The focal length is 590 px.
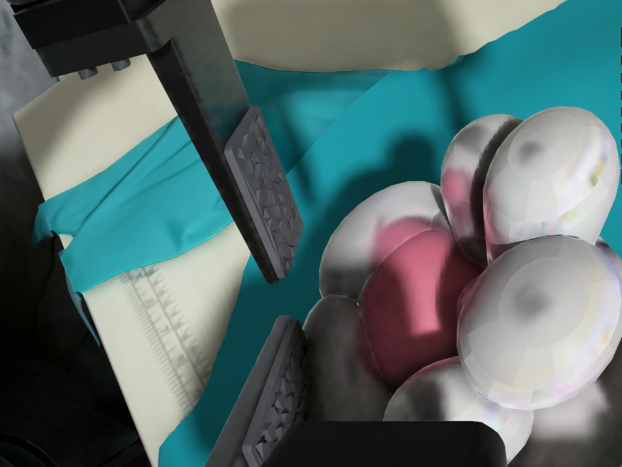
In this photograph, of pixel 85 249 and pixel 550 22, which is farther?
pixel 85 249

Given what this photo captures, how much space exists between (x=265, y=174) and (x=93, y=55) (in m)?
0.05

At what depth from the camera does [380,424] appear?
2.44 inches

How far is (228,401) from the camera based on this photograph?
31.4 centimetres

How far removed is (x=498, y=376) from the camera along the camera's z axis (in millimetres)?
97

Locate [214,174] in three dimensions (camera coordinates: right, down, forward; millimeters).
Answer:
(-22, -13, 133)

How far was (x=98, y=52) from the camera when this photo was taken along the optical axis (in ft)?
0.37

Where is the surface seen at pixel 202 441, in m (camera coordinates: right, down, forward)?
(-0.057, 0.108, 0.308)

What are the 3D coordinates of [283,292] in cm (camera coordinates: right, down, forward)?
(-1.6, 3.4, 33.5)

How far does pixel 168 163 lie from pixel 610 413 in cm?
36.2

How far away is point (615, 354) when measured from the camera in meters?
0.12

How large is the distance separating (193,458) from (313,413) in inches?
7.55

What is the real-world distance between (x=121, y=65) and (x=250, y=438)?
0.08 m

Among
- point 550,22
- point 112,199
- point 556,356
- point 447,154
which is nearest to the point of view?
point 556,356

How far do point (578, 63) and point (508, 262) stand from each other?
248 millimetres

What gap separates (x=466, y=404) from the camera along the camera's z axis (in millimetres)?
102

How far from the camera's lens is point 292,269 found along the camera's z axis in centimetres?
34.0

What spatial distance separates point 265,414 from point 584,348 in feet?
0.20

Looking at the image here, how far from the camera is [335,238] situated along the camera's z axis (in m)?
0.16

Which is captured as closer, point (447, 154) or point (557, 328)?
point (557, 328)

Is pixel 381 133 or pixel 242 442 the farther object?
pixel 381 133

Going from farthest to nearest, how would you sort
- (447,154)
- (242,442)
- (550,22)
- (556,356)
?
(550,22) > (447,154) > (242,442) > (556,356)

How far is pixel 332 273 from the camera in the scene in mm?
155
